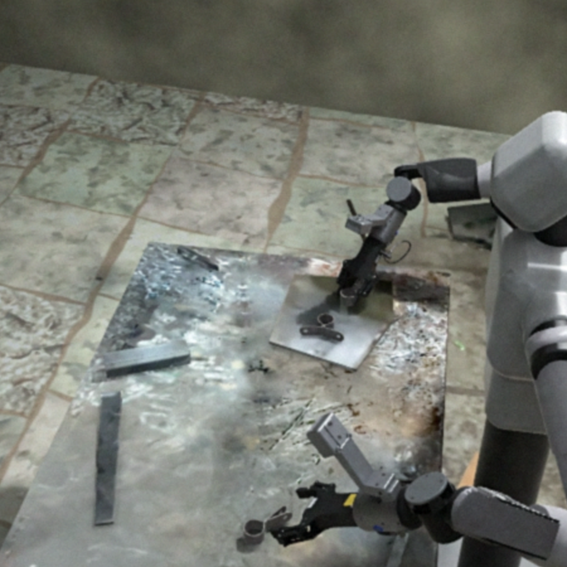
| Euclidean the surface at column 233, row 334–the grey steel block @ column 164, row 354 | 0.18 m |
| depth of the grey steel ring clamp @ column 271, row 521 | 1.63 m |
| the dark flat steel bar @ column 106, row 455 depth from viewpoint | 1.77 m |
| depth at the grey steel block @ column 164, row 354 | 1.95 m |
| depth at the grey flat steel bar @ column 396, row 552 | 1.60 m |
| the surface at column 233, row 334 camera depth | 2.05 m |
| depth to the surface at column 557, row 179 | 1.35 m |
